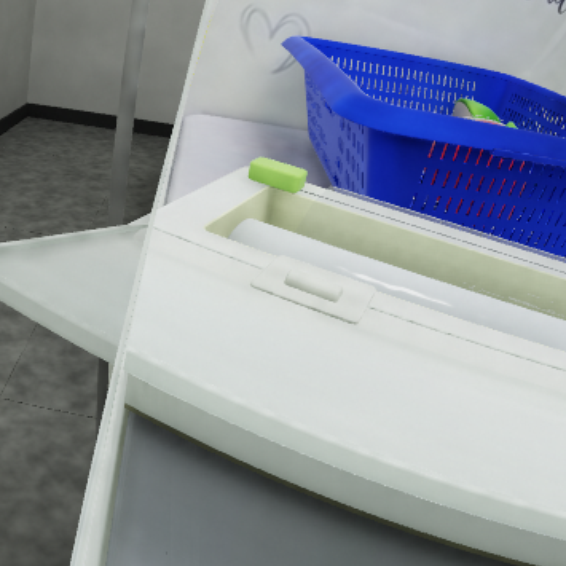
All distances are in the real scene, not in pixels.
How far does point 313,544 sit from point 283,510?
0.050 feet

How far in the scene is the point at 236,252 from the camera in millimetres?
168

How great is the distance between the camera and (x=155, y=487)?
0.169 meters

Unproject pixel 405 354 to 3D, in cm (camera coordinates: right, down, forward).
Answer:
(2.9, 1.8, 13.3)

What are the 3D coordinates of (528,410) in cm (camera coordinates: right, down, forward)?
(5.4, 3.0, 11.7)

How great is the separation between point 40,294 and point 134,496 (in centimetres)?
8.6

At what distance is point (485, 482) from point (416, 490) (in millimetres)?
14

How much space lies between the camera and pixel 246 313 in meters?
0.132

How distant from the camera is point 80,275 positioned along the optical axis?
0.122 metres

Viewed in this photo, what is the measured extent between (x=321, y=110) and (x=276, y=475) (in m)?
0.347

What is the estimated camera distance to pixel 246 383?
0.324 feet

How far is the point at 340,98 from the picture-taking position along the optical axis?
0.924ft

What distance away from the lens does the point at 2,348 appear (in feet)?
4.118

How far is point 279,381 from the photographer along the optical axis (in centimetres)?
10.3
